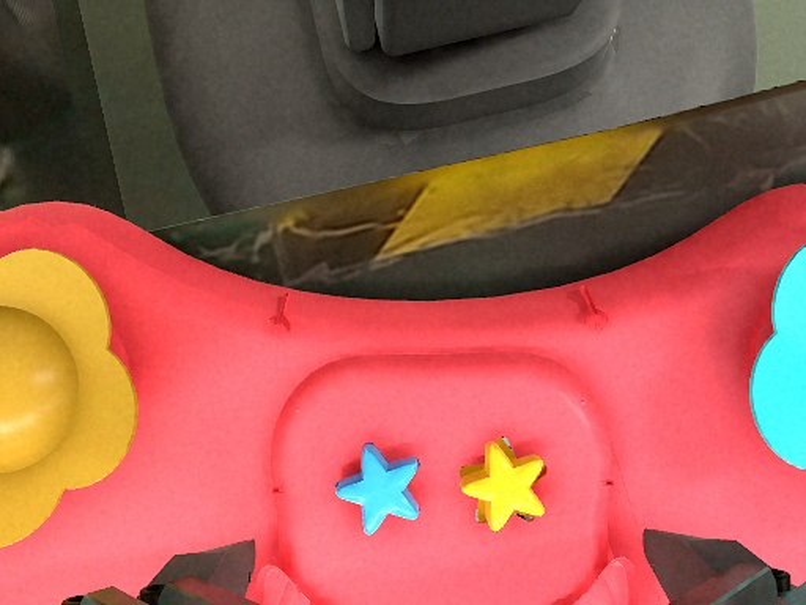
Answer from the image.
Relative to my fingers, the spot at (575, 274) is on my right.
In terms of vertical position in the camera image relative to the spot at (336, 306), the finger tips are further down.
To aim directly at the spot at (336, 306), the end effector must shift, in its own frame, up.
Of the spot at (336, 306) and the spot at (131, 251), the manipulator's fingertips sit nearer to the spot at (336, 306).
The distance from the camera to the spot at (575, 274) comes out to 0.252 m.
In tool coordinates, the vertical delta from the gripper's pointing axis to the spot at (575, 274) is 0.074 m up.
